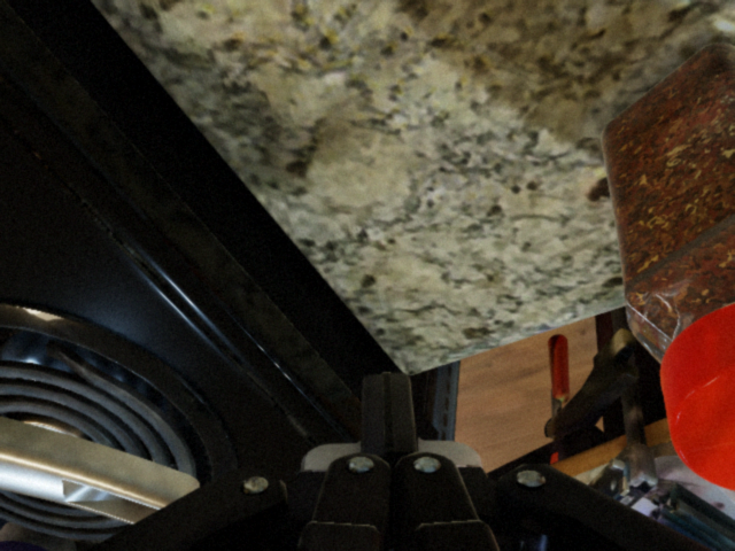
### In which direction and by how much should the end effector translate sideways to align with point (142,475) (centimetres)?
left 6.7 centimeters

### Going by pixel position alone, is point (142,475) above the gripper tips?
no

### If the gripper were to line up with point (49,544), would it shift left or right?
left

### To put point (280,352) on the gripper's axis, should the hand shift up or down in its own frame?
down

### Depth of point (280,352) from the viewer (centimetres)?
35.5 centimeters

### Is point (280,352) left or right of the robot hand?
left

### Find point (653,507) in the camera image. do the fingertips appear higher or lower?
higher

